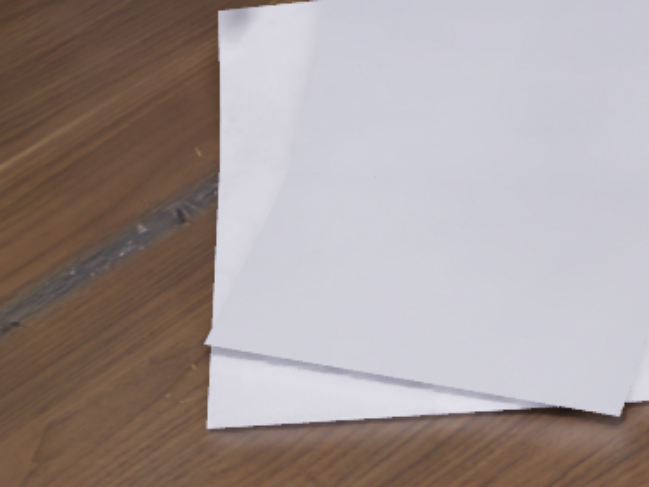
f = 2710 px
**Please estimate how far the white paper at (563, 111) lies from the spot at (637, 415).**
0.20 m

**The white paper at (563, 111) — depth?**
1.45 m

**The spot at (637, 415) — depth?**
1.33 m

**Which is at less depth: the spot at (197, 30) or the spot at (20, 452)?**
the spot at (20, 452)

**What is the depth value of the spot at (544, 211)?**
1.42 m

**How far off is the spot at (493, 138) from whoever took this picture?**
1.45 m

